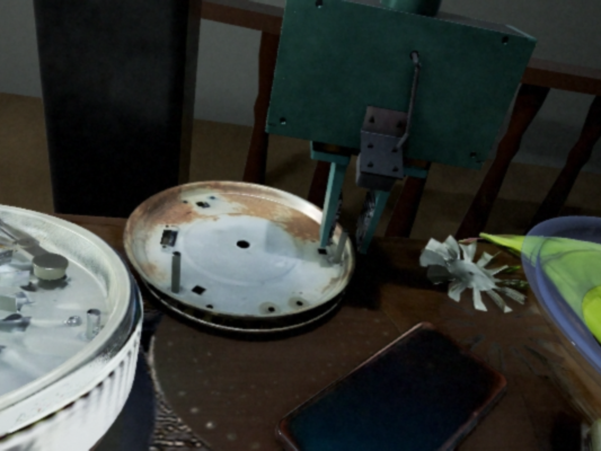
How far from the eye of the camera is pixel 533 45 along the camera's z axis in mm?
288

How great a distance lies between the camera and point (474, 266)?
455mm

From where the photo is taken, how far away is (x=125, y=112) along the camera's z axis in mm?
485

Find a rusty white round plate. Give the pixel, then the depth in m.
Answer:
(200, 254), 0.374 m

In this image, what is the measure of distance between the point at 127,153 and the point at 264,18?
779 millimetres

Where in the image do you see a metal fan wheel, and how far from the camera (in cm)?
(460,276), 43.7 cm

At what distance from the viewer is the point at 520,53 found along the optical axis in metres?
0.290

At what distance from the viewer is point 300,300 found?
1.158 ft

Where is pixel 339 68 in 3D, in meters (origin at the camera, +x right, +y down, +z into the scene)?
(0.024, -0.096, 0.295)

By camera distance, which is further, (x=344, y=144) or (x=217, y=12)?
(x=217, y=12)

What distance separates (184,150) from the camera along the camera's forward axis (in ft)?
1.852

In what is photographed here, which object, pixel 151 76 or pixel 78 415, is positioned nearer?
pixel 78 415

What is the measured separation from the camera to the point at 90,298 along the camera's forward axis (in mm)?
253

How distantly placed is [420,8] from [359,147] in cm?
9.0

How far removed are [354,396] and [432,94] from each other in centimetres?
19.3

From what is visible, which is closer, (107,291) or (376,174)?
(107,291)

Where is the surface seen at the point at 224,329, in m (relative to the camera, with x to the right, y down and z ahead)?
(-0.050, 0.070, 0.321)

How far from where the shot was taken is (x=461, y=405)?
303mm

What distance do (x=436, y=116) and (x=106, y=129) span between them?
0.342 metres
